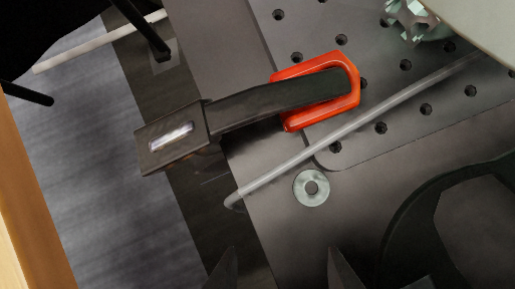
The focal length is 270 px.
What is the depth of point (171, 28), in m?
1.035
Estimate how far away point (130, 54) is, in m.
1.027
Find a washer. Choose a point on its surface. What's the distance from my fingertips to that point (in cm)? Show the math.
Where the fingertips would meet: at (282, 261), depth: about 10.3 cm
Washer: at (305, 178), depth: about 14.6 cm
Forward = object depth - fingertip depth = 14.6 - 10.3 = 4.3 cm
Right of the fingertips: about 1.3 cm
Down from the fingertips: about -2.8 cm
Total distance = sqrt(forward^2 + right^2 + down^2) = sqrt(4.3^2 + 1.3^2 + (-2.8)^2) = 5.3 cm
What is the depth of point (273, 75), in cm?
13.1
